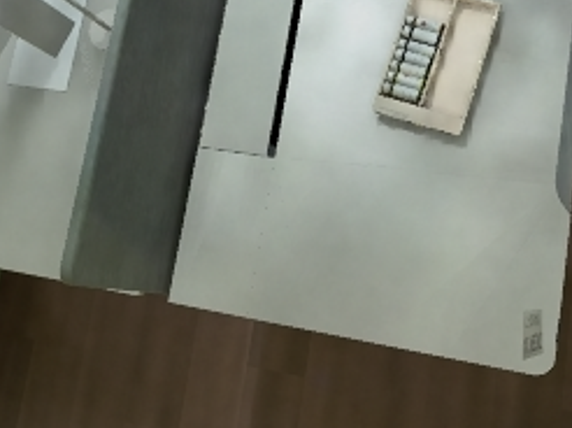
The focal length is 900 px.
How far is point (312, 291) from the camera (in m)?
1.81
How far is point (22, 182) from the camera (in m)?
2.04
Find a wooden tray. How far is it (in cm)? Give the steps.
Position in the image: (442, 112)
Edges: (393, 42), (481, 72)
Apparent size = sqrt((481 - 393)**2 + (72 - 42)**2) = 93 px
True size ~ 18.6 cm
Depth = focal length * true size / apparent size = 900 * 18.6 / 93 = 180.0 cm
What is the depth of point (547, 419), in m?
2.29
